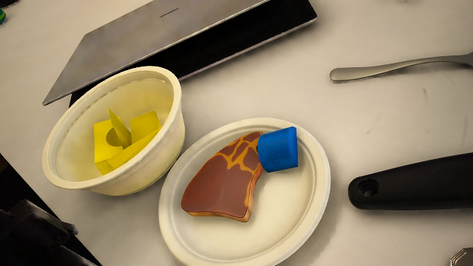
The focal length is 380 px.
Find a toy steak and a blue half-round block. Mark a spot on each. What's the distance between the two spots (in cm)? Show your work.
Toy steak: pixel (234, 197), depth ~ 31.0 cm
Blue half-round block: pixel (280, 146), depth ~ 31.0 cm
Gap in the image plane ~ 5.6 cm
Depth gap = 31.0 - 31.0 = 0.0 cm
Distance = sqrt(gap in the image plane**2 + depth gap**2) = sqrt(5.6**2 + 0.0**2) = 5.6 cm
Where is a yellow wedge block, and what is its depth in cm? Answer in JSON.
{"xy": [125, 136], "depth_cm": 38.3}
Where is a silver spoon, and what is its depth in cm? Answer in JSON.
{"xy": [357, 74], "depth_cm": 36.0}
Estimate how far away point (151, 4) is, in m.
0.598
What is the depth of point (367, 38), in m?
0.390
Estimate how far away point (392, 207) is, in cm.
25.7
